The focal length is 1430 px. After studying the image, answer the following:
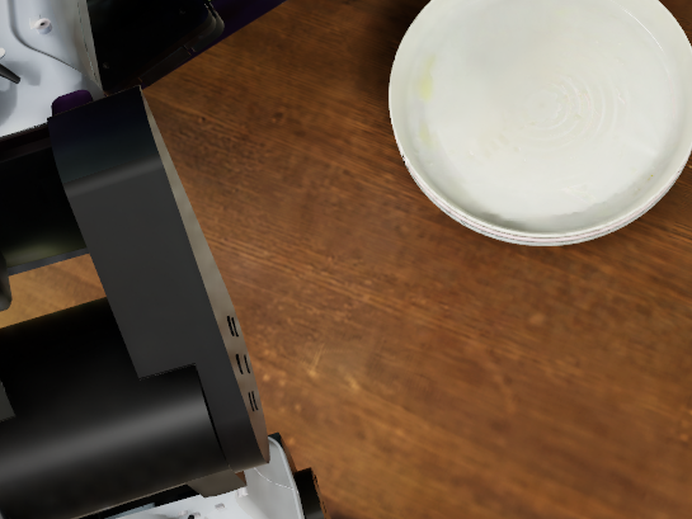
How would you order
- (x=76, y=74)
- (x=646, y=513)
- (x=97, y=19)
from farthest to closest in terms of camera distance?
(x=646, y=513) → (x=97, y=19) → (x=76, y=74)

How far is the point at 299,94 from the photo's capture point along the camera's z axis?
35.86 inches

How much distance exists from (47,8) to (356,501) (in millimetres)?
463

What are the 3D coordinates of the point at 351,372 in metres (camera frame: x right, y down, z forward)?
(0.003, 0.067, 0.848)

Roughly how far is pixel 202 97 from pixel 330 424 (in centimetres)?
23.1

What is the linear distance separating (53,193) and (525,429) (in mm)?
482

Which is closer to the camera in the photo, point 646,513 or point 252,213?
point 646,513

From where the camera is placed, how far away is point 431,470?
2.704ft

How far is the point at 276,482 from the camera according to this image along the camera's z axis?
614mm

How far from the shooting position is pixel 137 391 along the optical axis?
0.402 meters

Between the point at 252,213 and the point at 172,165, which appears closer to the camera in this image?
the point at 172,165

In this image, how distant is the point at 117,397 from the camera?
402 mm

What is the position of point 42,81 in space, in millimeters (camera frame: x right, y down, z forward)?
(-85, -50, 397)

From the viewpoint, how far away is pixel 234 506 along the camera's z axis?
1.671 feet

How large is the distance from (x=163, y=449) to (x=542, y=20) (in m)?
0.553

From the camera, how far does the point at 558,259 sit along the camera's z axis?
2.815ft

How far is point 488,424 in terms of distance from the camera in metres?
0.830
